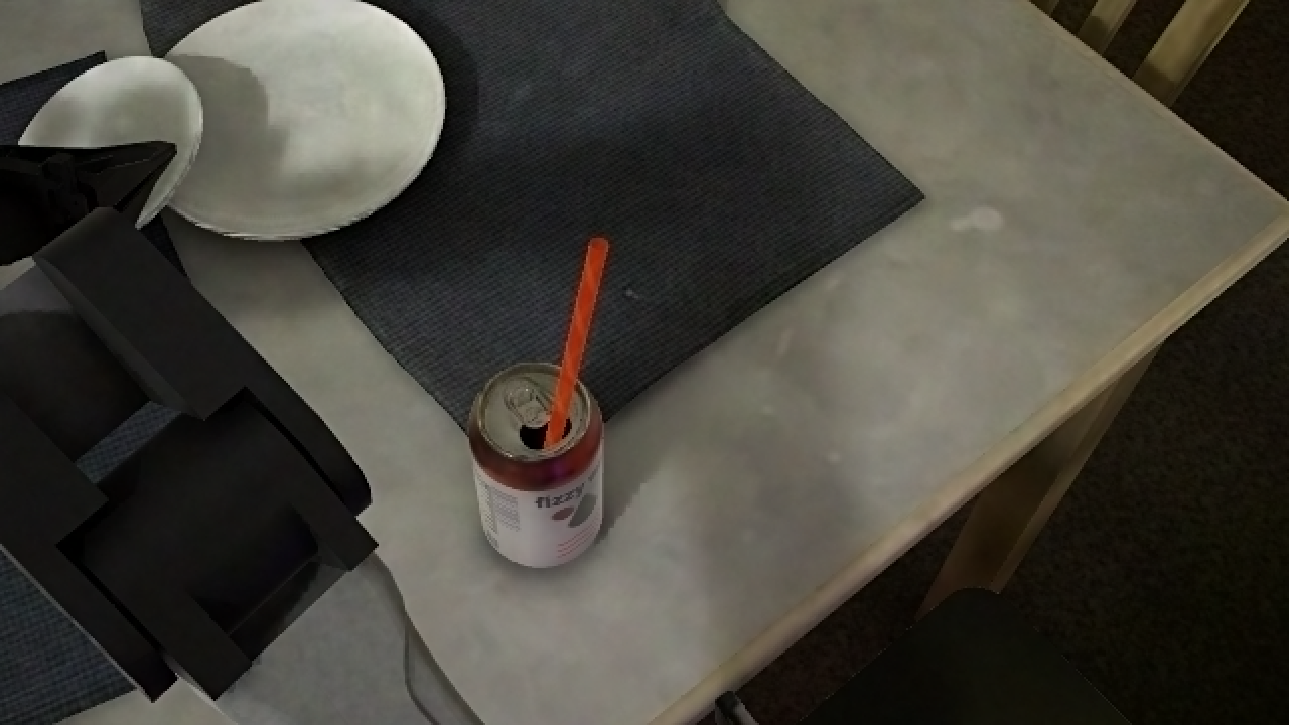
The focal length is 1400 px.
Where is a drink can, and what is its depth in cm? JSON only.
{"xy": [528, 492], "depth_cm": 66.6}
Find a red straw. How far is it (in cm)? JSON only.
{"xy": [562, 401], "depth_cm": 65.3}
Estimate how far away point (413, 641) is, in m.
0.445
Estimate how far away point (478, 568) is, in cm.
75.3
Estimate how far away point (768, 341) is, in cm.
83.3
